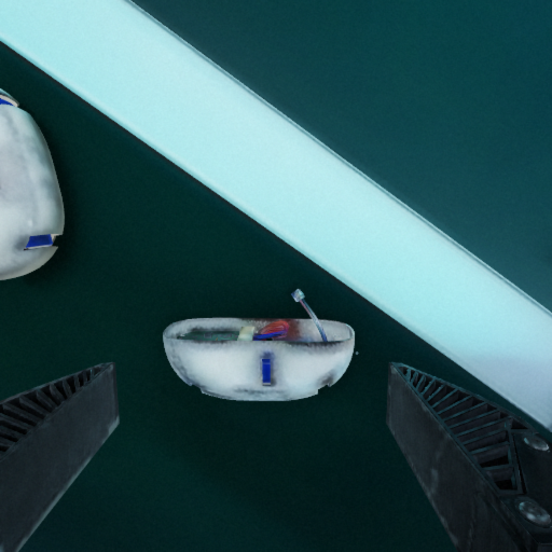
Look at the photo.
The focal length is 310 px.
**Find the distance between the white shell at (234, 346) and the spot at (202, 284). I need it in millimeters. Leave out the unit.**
45

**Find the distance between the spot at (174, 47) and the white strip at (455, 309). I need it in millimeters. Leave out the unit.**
204

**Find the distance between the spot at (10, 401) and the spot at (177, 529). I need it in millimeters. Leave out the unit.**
162

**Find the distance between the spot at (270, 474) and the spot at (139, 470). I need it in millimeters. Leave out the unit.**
81

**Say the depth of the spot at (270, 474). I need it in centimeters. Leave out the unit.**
19.3

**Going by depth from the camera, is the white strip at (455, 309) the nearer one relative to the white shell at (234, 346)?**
no

